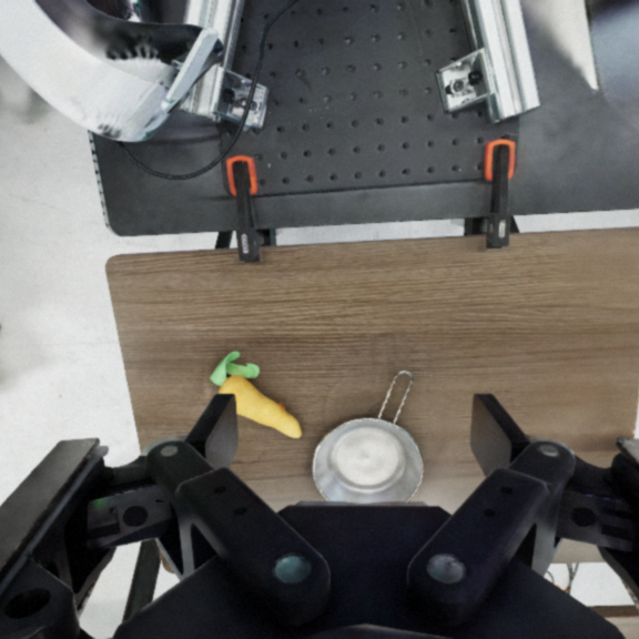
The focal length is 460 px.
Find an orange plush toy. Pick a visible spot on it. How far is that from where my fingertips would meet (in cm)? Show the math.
Where the fingertips would meet: at (351, 402), depth ≈ 17.8 cm
Orange plush toy: at (269, 415), depth ≈ 54.4 cm
Forward = object depth − fingertip depth = 54.4 − 17.8 = 36.6 cm
Right of the fingertips ≈ -9.2 cm
Down from the fingertips ≈ 8.2 cm
Total distance = √(forward² + right² + down²) = √(36.6² + (-9.2)² + 8.2²) = 38.6 cm
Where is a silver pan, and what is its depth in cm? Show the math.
Location: (374, 452)
Opposite edges: (317, 445), (410, 434)
Apparent size = √((410 − 317)² + (445 − 434)²) = 94 px
True size ≈ 11.3 cm
Distance = focal length × true size ÷ apparent size = 460 × 11.3 ÷ 94 = 55.3 cm
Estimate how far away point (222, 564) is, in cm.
8.5
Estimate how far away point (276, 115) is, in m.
0.47
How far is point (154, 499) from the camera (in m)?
0.12
